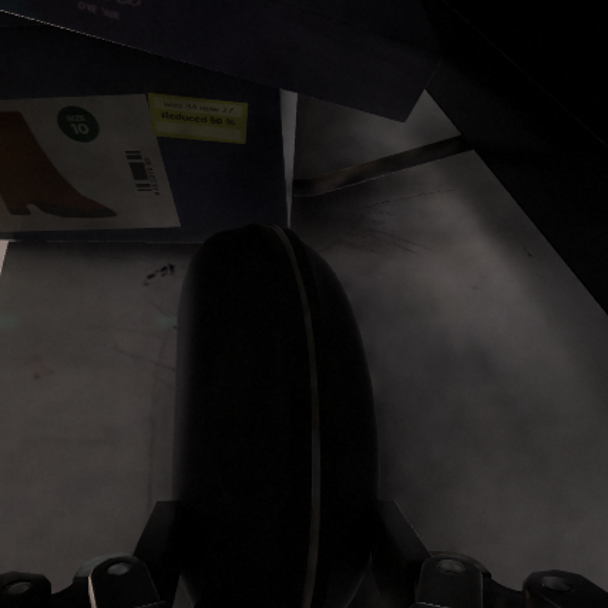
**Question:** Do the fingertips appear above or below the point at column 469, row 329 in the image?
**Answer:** below

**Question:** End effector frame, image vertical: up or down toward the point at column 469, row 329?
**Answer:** up

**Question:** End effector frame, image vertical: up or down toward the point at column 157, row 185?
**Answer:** up

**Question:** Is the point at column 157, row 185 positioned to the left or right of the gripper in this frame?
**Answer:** left

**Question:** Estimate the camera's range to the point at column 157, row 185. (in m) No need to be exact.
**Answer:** 0.25

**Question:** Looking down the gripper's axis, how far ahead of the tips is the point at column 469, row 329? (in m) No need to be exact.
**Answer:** 0.09

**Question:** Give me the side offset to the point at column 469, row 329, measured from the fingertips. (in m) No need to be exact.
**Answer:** 0.09 to the right

